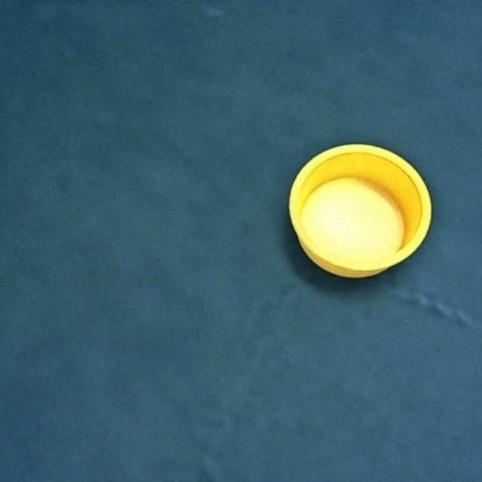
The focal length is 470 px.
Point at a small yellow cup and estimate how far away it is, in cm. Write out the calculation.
Pixel: (352, 207)
Edges: (299, 238), (420, 177)
Size in the image = sqrt((420 - 299)**2 + (238 - 177)**2) = 136 px
True size ~ 4.7 cm
Depth = focal length * true size / size in the image = 470 * 4.7 / 136 = 16.2 cm
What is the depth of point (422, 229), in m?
0.153
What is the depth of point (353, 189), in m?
0.179
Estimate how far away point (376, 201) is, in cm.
17.7
